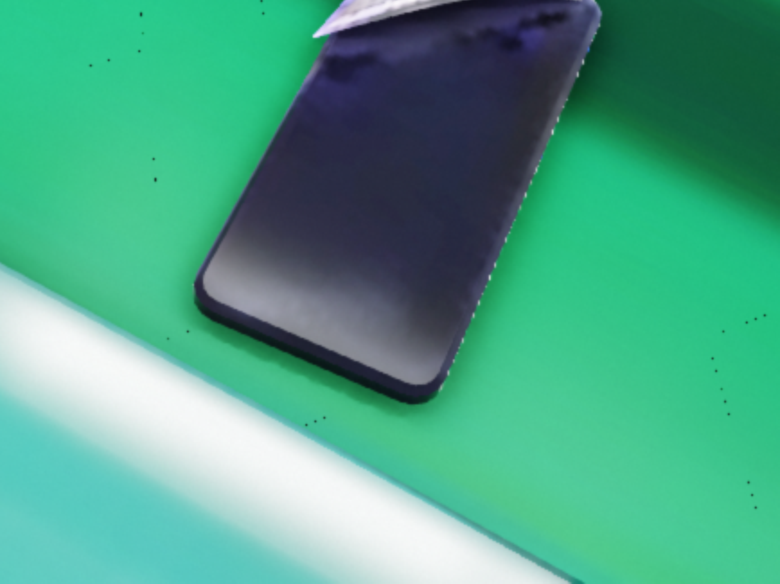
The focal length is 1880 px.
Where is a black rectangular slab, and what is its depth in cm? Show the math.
Position in the image: (403, 146)
Edges: (291, 104), (521, 204)
Size in pixels = √((521 − 291)² + (204 − 104)²) = 251 px
Actual size ≈ 8.0 cm
Depth = focal length × actual size ÷ size in pixels = 1880 × 8.0 ÷ 251 = 59.9 cm
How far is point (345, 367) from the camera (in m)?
0.55
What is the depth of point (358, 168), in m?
0.59
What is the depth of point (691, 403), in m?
0.57
